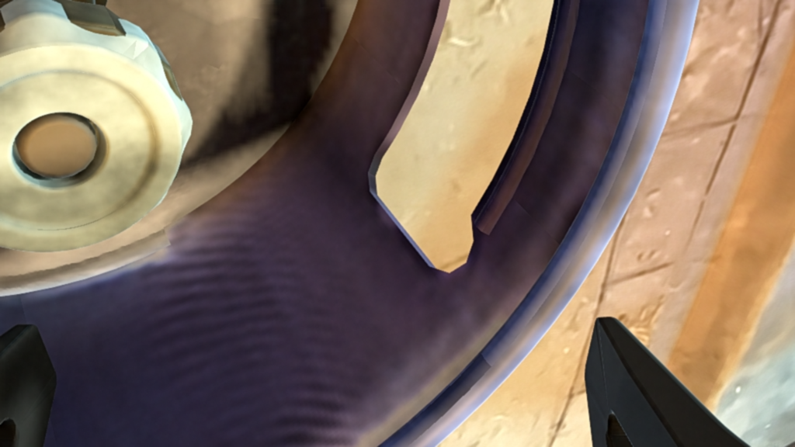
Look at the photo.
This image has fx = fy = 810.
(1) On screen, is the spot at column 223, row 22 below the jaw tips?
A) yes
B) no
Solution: B
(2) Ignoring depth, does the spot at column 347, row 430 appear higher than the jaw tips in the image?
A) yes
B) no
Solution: B
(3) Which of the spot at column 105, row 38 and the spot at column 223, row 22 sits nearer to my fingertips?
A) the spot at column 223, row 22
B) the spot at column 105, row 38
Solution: B
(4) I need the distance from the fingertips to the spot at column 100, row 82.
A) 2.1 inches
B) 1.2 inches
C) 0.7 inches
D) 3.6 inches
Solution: A
